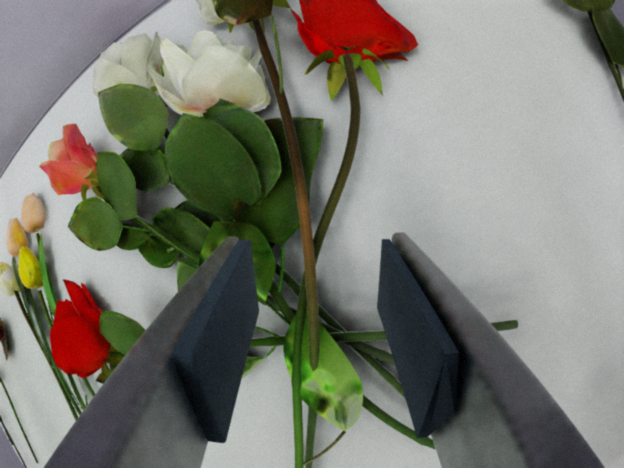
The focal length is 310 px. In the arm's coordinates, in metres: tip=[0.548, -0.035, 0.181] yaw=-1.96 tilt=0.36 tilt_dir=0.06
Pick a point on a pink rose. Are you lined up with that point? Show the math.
Pink rose: at (86, 168)
Where the gripper would land: (344, 249)
Gap right in the image ≈ -0.171 m
Gap up in the image ≈ 0.059 m
Image right, in the arm's axes = (cos(yaw), sin(yaw)) = (cos(-1.96), sin(-1.96)) = (-0.379, -0.925)
Image up, in the arm's axes = (-sin(yaw), cos(yaw)) = (0.925, -0.379)
Move = gap right × image right + gap up × image up = -0.171 × (-0.379, -0.925) + 0.059 × (0.925, -0.379) = (0.119, 0.136) m
New position = tip + move = (0.548, -0.035) + (0.119, 0.136) = (0.667, 0.101) m
Distance to move = √(0.119² + 0.136²) = 0.181 m
Lined up (within 0.02 m)? 0.181 ≥ 0.02, so no
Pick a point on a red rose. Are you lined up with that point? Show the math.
Red rose: at (368, 34)
Where the gripper would land: (344, 249)
Gap right in the image ≈ 0.022 m
Gap up in the image ≈ 0.127 m
Image right, in the arm's axes = (cos(yaw), sin(yaw)) = (cos(-1.96), sin(-1.96)) = (-0.379, -0.925)
Image up, in the arm's axes = (-sin(yaw), cos(yaw)) = (0.925, -0.379)
Move = gap right × image right + gap up × image up = 0.022 × (-0.379, -0.925) + 0.127 × (0.925, -0.379) = (0.109, -0.068) m
New position = tip + move = (0.548, -0.035) + (0.109, -0.068) = (0.657, -0.103) m
Distance to move = √(0.109² + (-0.068)²) = 0.128 m
Lined up (within 0.02 m)? 0.128 ≥ 0.02, so no
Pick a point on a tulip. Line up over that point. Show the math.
Tulip: at (32, 270)
Where the gripper would land: (344, 249)
Gap right in the image ≈ -0.287 m
Gap up in the image ≈ -0.019 m
Image right, in the arm's axes = (cos(yaw), sin(yaw)) = (cos(-1.96), sin(-1.96)) = (-0.379, -0.925)
Image up, in the arm's axes = (-sin(yaw), cos(yaw)) = (0.925, -0.379)
Move = gap right × image right + gap up × image up = -0.287 × (-0.379, -0.925) + (-0.019) × (0.925, -0.379) = (0.091, 0.273) m
New position = tip + move = (0.548, -0.035) + (0.091, 0.273) = (0.639, 0.238) m
Distance to move = √(0.091² + 0.273²) = 0.288 m
Lined up before moving (within 0.02 m)? 0.288 ≥ 0.02, so no
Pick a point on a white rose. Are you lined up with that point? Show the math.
White rose: at (185, 71)
Where the gripper would land: (344, 249)
Gap right in the image ≈ -0.082 m
Gap up in the image ≈ 0.105 m
Image right, in the arm's axes = (cos(yaw), sin(yaw)) = (cos(-1.96), sin(-1.96)) = (-0.379, -0.925)
Image up, in the arm's axes = (-sin(yaw), cos(yaw)) = (0.925, -0.379)
Move = gap right × image right + gap up × image up = -0.082 × (-0.379, -0.925) + 0.105 × (0.925, -0.379) = (0.128, 0.036) m
New position = tip + move = (0.548, -0.035) + (0.128, 0.036) = (0.676, 0.001) m
Distance to move = √(0.128² + 0.036²) = 0.133 m
Lined up (within 0.02 m)? 0.133 ≥ 0.02, so no
